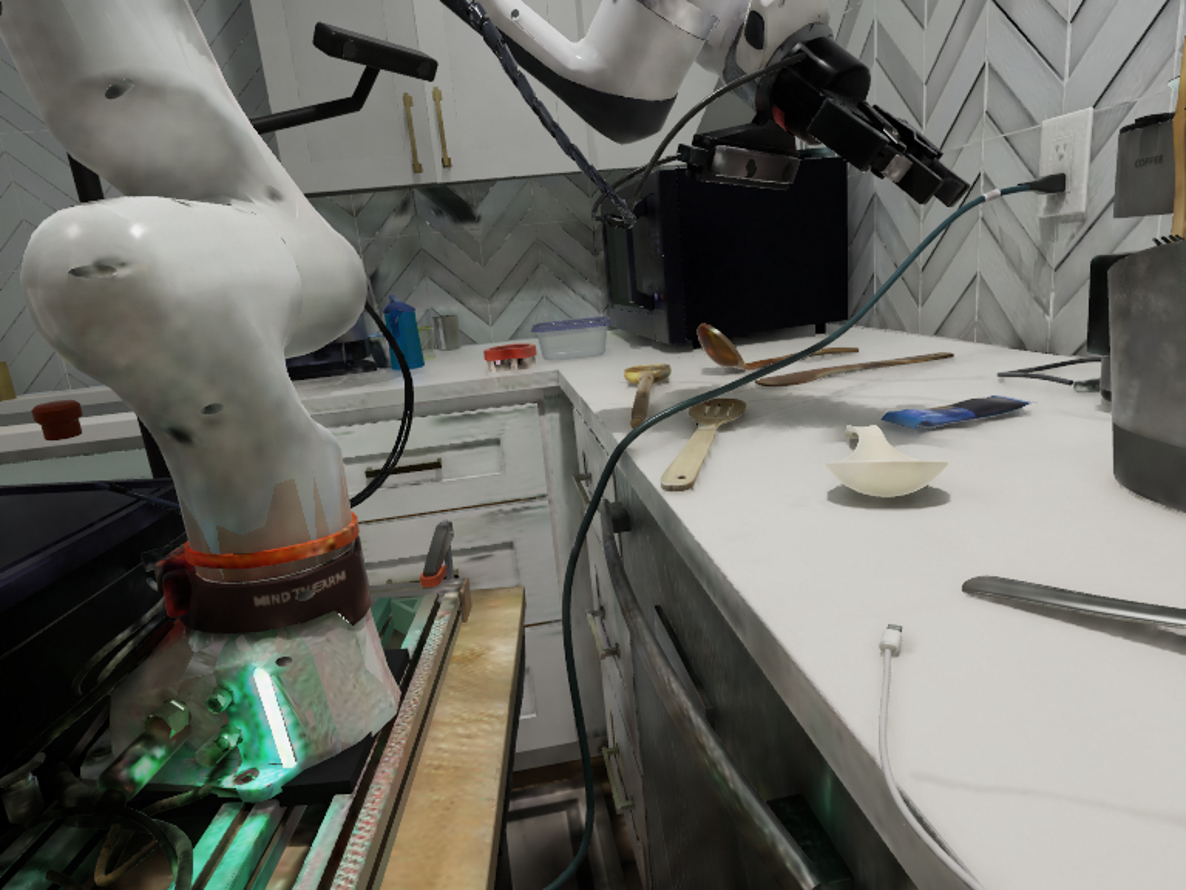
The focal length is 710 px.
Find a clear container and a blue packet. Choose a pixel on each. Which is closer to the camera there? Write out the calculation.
Clear container: pixel (552, 343), depth ≈ 138.9 cm
Blue packet: pixel (925, 416), depth ≈ 65.3 cm
Depths: 65.3 < 138.9
Closer: blue packet
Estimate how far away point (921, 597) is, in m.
0.358
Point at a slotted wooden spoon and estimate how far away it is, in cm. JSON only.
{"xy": [681, 465], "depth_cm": 59.4}
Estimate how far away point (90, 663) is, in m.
0.520
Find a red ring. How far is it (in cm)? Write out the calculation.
Pixel: (515, 354)
Edges: (485, 359), (537, 354)
Size in the image = sqrt((537 - 485)^2 + (359 - 354)^2) = 52 px
Physical size ≈ 9.7 cm
Depth = focal length * physical size / size in the image = 710 * 9.7 / 52 = 132.4 cm
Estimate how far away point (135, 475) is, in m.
1.239
